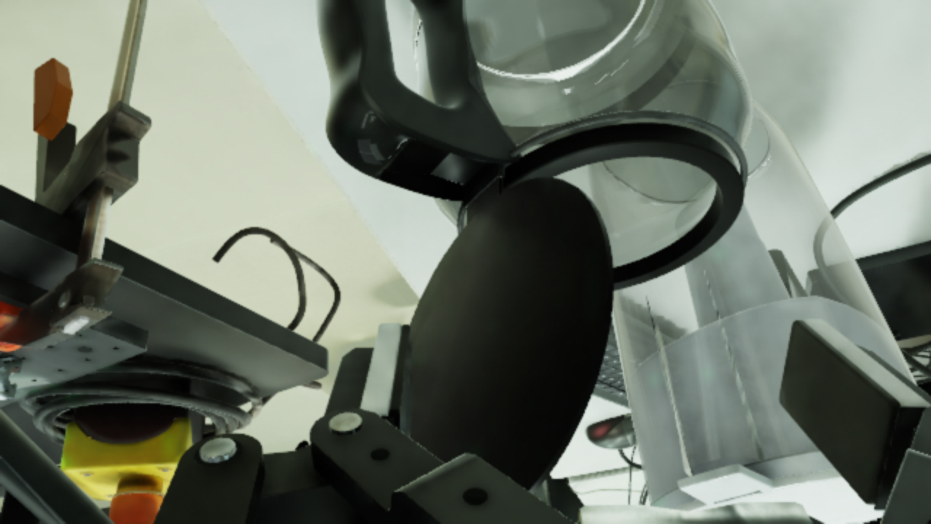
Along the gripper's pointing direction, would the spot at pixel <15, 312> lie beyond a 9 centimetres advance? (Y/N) Y
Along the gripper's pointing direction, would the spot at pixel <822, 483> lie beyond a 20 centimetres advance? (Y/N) N
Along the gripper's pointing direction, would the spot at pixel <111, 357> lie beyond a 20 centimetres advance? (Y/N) Y
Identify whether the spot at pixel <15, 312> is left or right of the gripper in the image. left
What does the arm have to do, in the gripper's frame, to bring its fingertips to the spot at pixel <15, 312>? left by 26.9 centimetres / down by 7.7 centimetres / forward by 19.4 centimetres
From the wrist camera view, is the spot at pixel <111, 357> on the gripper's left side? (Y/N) Y
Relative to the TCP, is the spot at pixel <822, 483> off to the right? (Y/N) Y
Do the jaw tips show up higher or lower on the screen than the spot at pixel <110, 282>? lower
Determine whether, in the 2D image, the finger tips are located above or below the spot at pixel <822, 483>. above
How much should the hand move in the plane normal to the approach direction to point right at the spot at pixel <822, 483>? right by 12.9 centimetres / down by 12.1 centimetres
